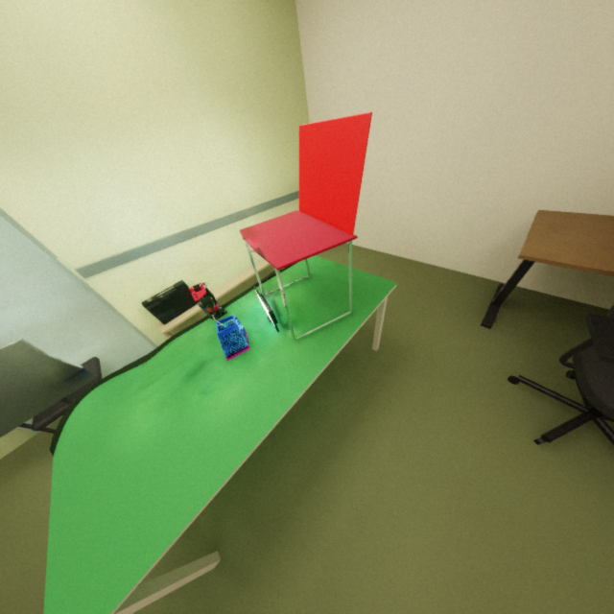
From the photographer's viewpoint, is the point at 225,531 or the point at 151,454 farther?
the point at 225,531

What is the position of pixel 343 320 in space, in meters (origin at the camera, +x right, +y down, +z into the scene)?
(0.206, 0.078, 1.048)

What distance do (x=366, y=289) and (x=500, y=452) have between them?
1239 millimetres

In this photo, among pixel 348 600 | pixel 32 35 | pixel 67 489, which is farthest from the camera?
pixel 32 35

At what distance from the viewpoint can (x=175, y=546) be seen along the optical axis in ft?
3.524

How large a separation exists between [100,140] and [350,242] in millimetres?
1931

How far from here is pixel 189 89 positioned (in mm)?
1514

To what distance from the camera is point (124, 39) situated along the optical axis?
4.007 ft

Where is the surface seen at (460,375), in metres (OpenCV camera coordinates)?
(1.169, 0.524, 1.436)

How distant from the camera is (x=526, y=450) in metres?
1.099

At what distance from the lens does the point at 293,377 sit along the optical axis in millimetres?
869

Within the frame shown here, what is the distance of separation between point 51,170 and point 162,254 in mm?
760

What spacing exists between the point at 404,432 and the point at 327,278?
3.792 ft

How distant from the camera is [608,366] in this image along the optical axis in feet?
2.997

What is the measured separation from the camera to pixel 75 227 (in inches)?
54.59

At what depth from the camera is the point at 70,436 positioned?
33.68 inches

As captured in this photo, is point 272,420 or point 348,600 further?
point 348,600
